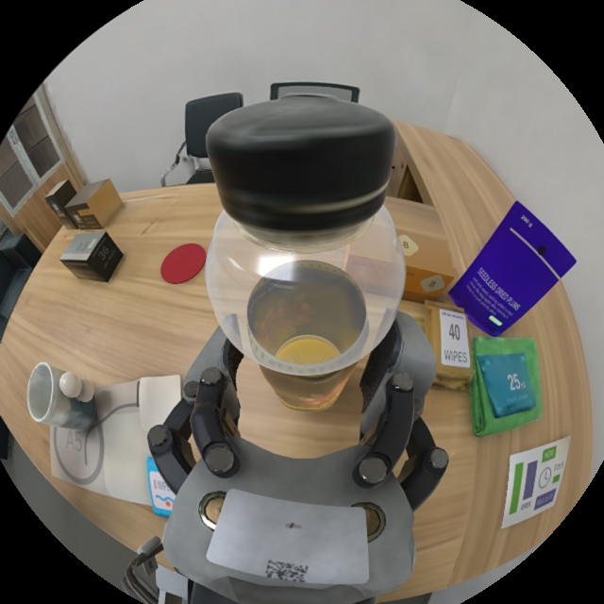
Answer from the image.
If the gripper were to line up with the teal sachet at (499,385), would it shift left or right? Tell me briefly.
It's right for the teal sachet at (499,385).

how far in front of the tool tip is the teal sachet at (499,385), along the approach
Round it. Tell me briefly.
About 0.03 meters.

